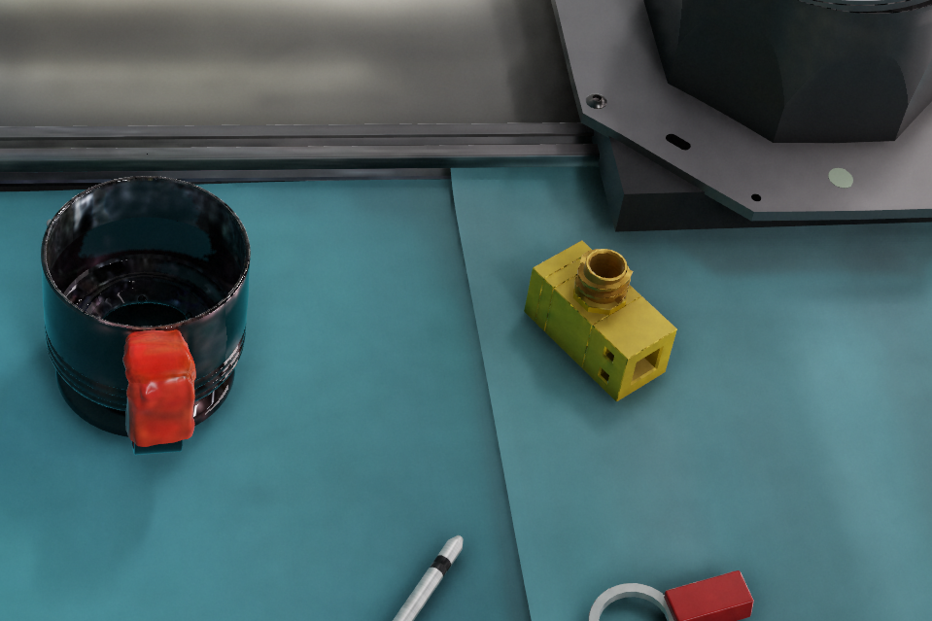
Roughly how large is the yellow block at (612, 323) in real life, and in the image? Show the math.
Real size ≈ 6.2 cm
Endpoints: (548, 259), (662, 373)
Size in the image = √((662 - 548)² + (373 - 259)²) = 161 px
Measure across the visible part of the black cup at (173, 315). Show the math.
Real size ≈ 7.1 cm
Endpoints: (43, 315), (246, 315)
Size in the image = 246 - 43 = 203 px
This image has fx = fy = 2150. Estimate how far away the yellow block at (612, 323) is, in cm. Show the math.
Distance = focal length × real size / size in the image = 2150 × 6.2 / 161 = 82.8 cm
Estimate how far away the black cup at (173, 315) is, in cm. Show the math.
Distance = focal length × real size / size in the image = 2150 × 7.1 / 203 = 75.2 cm
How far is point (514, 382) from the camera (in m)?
0.820
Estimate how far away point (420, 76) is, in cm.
94.1
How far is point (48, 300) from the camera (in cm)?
75.4
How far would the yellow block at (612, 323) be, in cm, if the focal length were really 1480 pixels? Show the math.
Distance = focal length × real size / size in the image = 1480 × 6.2 / 161 = 57.0 cm
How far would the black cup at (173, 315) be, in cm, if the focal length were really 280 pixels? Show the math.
Distance = focal length × real size / size in the image = 280 × 7.1 / 203 = 9.8 cm
